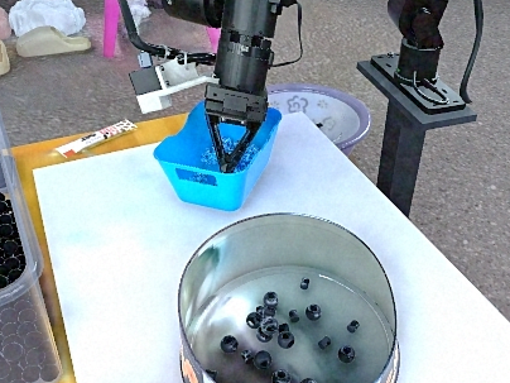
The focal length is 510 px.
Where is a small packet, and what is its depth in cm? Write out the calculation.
Location: (90, 138)
Endpoints: (60, 153), (132, 123)
Size in pixels = √((132 - 60)² + (153 - 123)²) = 78 px
Real size ≈ 10.8 cm
Depth = focal length × real size / size in pixels = 510 × 10.8 / 78 = 70.6 cm
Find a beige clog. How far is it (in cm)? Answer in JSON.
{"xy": [37, 44], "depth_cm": 192.1}
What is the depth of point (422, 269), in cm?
53.3
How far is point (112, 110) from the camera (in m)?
1.700
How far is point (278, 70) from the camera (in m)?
1.958
